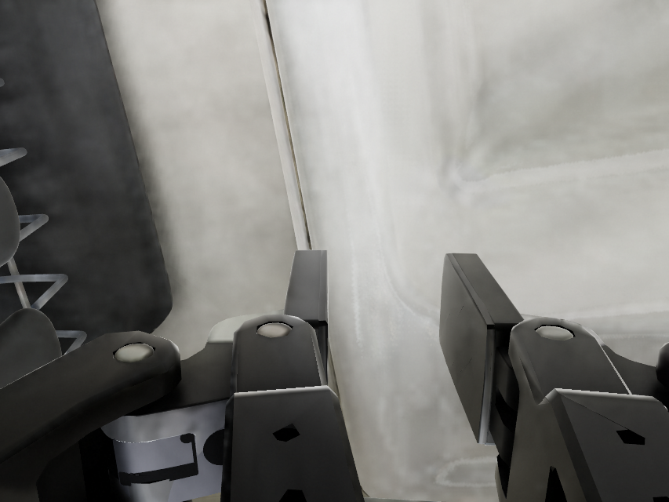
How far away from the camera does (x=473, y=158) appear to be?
18.25 inches

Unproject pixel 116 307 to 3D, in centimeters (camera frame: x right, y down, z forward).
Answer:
(-11.7, 3.0, 32.3)

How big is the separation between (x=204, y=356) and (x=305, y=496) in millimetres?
44

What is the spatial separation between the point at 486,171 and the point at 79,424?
1.406 ft

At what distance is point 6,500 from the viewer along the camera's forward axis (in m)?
0.06

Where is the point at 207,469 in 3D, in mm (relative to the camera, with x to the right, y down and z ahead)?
(-17, 30, 82)

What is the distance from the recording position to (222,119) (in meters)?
0.30

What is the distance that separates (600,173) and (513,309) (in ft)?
1.27

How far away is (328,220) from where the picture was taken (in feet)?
0.98

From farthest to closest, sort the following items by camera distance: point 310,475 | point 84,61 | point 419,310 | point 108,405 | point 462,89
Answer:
point 462,89 → point 419,310 → point 84,61 → point 108,405 → point 310,475

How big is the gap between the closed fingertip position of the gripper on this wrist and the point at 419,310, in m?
0.19

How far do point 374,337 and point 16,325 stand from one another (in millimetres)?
167

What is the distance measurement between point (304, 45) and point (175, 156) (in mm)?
94

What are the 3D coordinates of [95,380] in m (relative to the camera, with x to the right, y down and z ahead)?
(-0.029, 0.016, 0.073)

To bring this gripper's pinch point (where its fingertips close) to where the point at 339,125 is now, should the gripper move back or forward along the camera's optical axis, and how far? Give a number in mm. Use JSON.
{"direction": "forward", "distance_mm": 146}

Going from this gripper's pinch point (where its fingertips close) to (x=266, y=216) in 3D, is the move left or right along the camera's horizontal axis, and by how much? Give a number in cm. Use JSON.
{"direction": "left", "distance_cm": 4.7}

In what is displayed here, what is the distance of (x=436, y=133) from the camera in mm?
441

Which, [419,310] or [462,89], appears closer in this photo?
[419,310]

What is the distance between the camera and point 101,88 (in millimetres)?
282

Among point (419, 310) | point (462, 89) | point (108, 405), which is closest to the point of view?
point (108, 405)

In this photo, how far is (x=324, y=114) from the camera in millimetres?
278

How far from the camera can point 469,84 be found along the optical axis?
0.45 metres

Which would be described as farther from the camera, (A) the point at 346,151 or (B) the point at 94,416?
(A) the point at 346,151

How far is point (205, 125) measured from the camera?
30.6 centimetres

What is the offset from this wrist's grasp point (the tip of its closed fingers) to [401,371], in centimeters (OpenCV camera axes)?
(2.5, 5.5, 19.2)

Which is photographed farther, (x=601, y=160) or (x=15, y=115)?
(x=601, y=160)

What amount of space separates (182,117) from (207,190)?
39 millimetres
